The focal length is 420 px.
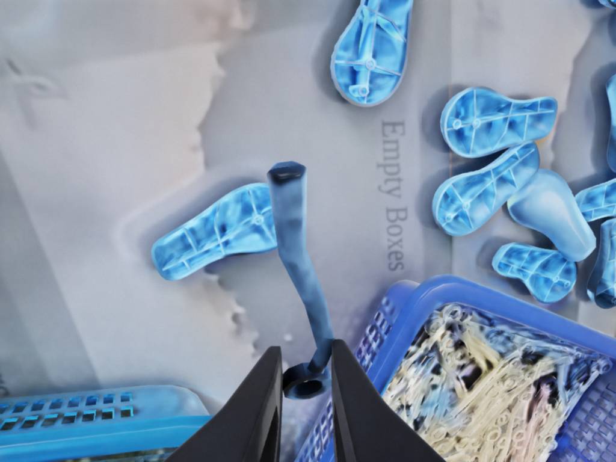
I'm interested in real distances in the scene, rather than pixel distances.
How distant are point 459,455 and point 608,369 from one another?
0.458 ft

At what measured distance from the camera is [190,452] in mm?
65

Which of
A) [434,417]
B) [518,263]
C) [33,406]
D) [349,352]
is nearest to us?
[349,352]

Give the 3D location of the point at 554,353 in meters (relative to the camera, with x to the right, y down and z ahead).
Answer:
(0.185, 0.092, 0.317)

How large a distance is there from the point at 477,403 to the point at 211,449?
0.296 m

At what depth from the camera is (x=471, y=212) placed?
0.257 metres

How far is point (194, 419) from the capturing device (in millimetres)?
181

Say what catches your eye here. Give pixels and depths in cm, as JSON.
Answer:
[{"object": "blue lever", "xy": [280, 178], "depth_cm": 6.7}, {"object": "light blue plastic cover", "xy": [470, 116], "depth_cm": 22.9}]

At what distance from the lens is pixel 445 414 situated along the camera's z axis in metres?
0.303

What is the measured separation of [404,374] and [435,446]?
8.1cm

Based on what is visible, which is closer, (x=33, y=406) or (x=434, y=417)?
(x=33, y=406)

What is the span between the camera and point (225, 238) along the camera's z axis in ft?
0.683

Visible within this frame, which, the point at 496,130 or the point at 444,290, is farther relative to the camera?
the point at 496,130

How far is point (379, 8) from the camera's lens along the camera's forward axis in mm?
202

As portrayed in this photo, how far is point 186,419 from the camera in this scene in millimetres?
180

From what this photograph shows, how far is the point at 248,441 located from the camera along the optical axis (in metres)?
0.068

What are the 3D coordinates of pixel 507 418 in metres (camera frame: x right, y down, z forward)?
(0.154, 0.145, 0.326)

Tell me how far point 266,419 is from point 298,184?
48 millimetres
